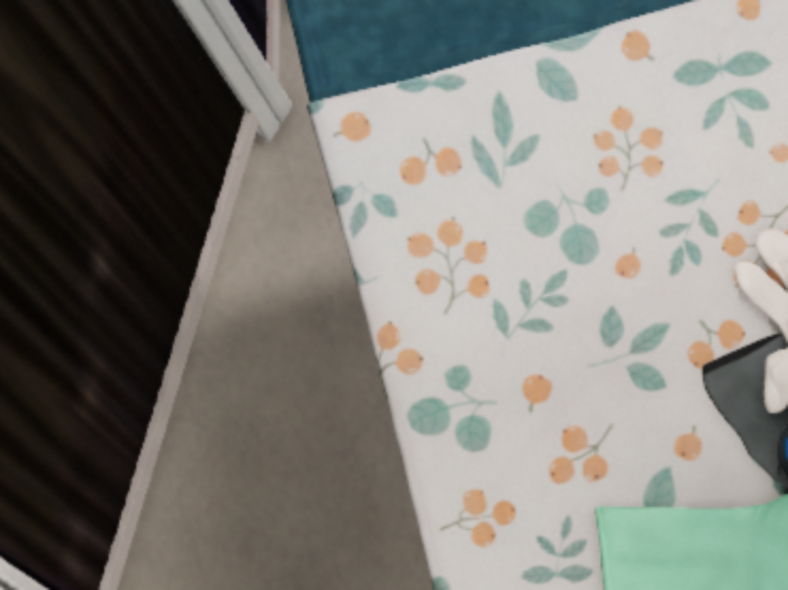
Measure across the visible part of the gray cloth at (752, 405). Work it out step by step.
True size ≈ 10.1 cm
Edge pixels: (742, 347), (763, 468)
Size in pixels = √((763 - 742)² + (468 - 347)²) = 123 px
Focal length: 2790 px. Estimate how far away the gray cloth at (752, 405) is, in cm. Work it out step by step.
Distance from the camera = focal length × true size / size in pixels = 2790 × 10.1 / 123 = 229.1 cm
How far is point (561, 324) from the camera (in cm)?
225.2
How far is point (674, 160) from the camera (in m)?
2.273
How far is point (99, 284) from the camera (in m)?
2.764
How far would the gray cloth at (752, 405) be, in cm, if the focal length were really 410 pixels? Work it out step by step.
Distance from the camera = focal length × true size / size in pixels = 410 × 10.1 / 123 = 33.7 cm
